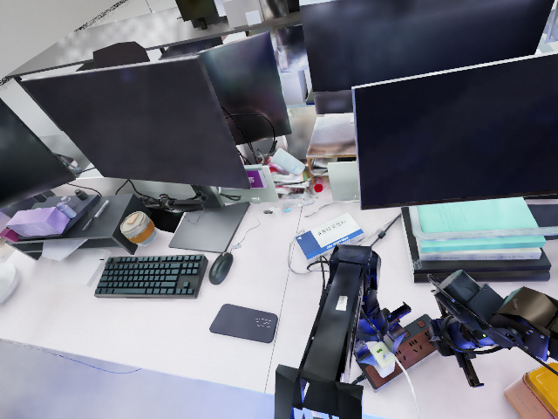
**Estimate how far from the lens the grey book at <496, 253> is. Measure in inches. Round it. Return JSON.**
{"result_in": 27}

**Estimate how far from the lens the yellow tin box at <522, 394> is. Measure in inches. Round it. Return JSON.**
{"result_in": 20}

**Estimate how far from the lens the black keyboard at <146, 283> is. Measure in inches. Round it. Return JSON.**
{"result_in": 36}

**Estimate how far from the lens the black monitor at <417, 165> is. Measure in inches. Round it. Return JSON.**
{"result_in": 24}

